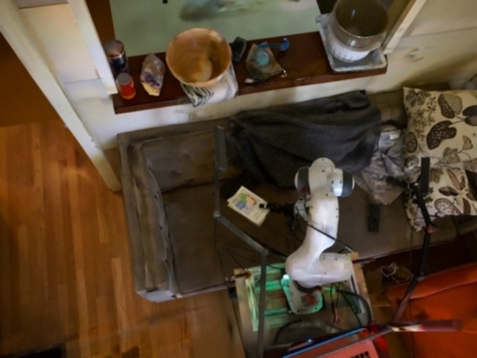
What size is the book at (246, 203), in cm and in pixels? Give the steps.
True span ~ 19.7 cm
Edge pixels: (234, 195), (266, 216)
Span in the image = sqrt((266 - 234)**2 + (216 - 195)**2) = 38 px
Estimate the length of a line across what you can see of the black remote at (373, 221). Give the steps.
True span ~ 15.9 cm
Edge pixels: (373, 232), (375, 203)
Span in the image = sqrt((375 - 373)**2 + (232 - 203)**2) = 29 px
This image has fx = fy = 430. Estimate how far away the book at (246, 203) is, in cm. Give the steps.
Depth = focal length * true span / span in the image = 430 * 19.7 / 38 = 222.9 cm
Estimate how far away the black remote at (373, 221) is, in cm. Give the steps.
Depth = focal length * true span / span in the image = 430 * 15.9 / 29 = 235.8 cm
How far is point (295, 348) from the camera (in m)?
1.677
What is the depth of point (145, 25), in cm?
221.6
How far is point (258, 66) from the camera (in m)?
1.972
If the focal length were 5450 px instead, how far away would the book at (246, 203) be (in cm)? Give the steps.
Depth = focal length * true span / span in the image = 5450 * 19.7 / 38 = 2825.4 cm
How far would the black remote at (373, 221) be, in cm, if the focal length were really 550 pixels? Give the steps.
Depth = focal length * true span / span in the image = 550 * 15.9 / 29 = 301.6 cm
